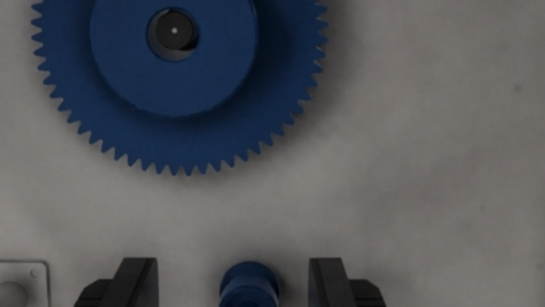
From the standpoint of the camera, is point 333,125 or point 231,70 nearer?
point 231,70

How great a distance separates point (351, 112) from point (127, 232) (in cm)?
5.9

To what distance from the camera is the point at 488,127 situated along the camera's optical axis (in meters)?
0.195

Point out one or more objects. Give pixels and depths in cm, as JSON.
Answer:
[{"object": "large blue disc", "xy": [231, 117], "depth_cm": 18.4}]

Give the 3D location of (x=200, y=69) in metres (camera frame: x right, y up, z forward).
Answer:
(-0.014, 0.017, 0.172)

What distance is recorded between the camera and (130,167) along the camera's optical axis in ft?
0.647

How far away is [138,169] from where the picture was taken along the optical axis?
0.647 feet

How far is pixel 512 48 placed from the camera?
0.627ft

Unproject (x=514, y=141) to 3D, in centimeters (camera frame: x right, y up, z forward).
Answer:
(5.5, 0.3, 19.6)

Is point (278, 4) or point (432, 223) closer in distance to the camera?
point (278, 4)

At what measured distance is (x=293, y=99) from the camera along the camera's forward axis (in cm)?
18.4

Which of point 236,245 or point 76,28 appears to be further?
point 236,245

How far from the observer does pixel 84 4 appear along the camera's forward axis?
0.180m

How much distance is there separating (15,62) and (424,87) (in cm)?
9.2

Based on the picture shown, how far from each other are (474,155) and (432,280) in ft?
0.103

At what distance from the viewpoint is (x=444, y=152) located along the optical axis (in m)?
0.196

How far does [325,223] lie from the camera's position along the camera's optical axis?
0.656ft

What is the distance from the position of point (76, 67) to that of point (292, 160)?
0.171 ft
